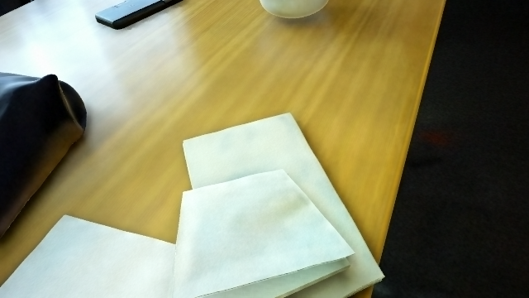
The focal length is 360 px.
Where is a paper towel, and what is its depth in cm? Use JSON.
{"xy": [227, 256], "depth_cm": 22.0}
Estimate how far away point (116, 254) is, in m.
0.277
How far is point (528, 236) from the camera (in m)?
1.063
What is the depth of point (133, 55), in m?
0.525
